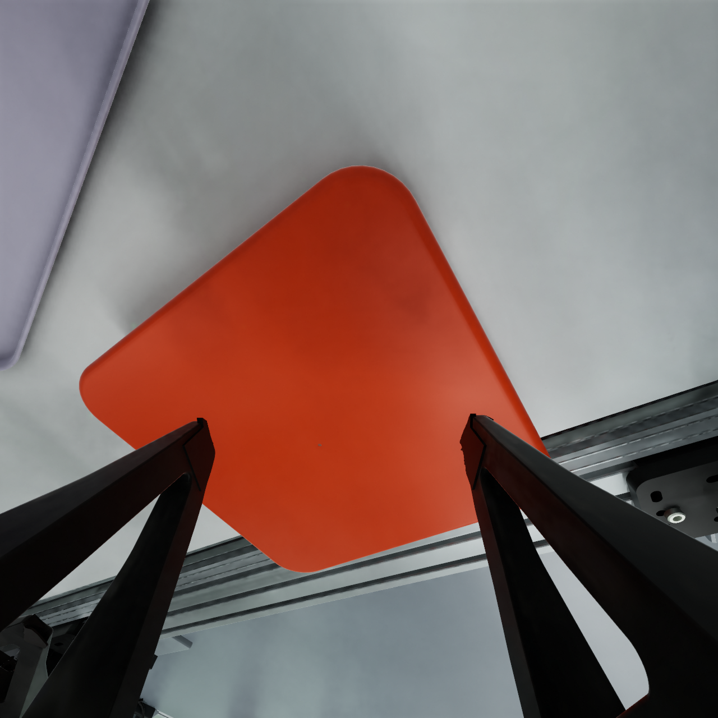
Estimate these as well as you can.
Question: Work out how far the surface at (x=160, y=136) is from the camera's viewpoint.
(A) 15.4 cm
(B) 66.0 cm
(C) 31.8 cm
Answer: (A) 15.4 cm

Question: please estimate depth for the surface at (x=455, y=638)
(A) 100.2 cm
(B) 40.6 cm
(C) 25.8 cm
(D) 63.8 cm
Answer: (B) 40.6 cm

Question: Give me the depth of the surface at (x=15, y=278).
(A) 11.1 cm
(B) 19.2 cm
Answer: (B) 19.2 cm

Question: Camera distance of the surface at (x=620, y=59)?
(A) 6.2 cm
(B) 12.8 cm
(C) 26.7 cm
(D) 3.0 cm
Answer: (B) 12.8 cm

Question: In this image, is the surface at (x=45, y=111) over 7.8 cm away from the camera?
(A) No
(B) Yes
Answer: (B) Yes

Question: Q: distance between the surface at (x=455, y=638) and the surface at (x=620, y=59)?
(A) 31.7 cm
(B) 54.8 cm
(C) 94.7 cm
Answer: (B) 54.8 cm

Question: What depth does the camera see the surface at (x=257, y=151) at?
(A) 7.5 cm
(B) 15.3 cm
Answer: (B) 15.3 cm

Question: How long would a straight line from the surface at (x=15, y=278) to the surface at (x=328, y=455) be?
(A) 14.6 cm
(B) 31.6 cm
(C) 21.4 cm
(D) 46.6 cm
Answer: (C) 21.4 cm

